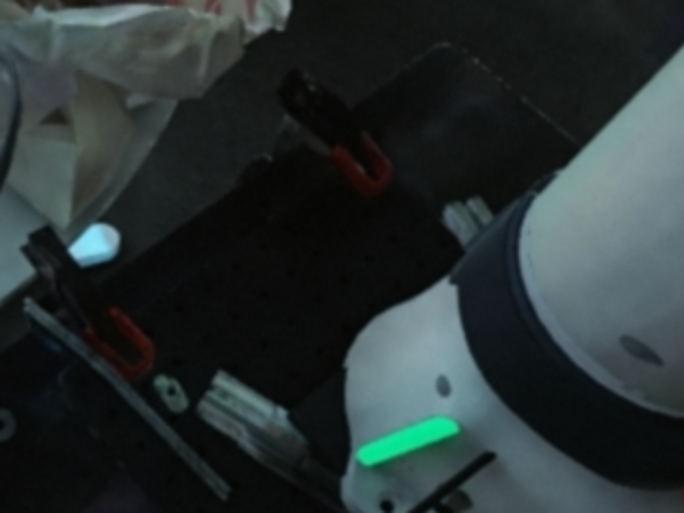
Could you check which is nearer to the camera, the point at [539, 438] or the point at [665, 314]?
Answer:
the point at [665, 314]
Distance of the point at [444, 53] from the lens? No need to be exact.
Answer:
64 cm
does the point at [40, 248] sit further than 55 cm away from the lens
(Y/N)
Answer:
N
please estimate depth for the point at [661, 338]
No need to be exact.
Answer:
25 cm
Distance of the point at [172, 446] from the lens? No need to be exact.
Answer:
35 cm
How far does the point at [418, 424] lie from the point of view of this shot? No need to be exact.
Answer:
32 cm
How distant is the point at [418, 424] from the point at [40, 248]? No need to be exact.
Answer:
22 cm
